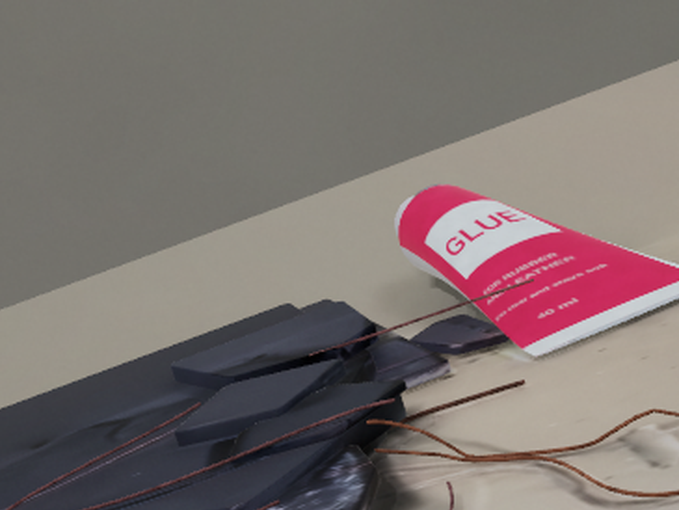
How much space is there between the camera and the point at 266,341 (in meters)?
0.519

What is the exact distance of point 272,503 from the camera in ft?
1.315

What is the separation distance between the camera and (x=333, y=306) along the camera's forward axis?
53.6 centimetres

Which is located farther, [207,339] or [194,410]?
[207,339]

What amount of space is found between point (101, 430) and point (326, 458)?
0.100 meters

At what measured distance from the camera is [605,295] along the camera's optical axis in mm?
498

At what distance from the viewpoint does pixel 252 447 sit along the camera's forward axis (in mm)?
433

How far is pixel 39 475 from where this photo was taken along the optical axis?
47.6 cm

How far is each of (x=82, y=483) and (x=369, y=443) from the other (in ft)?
0.253

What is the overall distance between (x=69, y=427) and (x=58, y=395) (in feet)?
0.141

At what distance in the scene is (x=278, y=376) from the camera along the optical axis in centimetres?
48.1

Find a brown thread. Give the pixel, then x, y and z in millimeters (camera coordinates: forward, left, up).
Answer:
[484,458], at (407, -33, -47)

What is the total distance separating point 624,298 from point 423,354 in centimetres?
5.9

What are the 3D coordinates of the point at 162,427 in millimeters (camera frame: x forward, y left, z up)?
(469, 47, -45)

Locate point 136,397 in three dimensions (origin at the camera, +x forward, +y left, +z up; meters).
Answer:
(0.525, 0.060, -0.042)

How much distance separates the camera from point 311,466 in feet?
1.376

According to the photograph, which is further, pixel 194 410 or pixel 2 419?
pixel 2 419
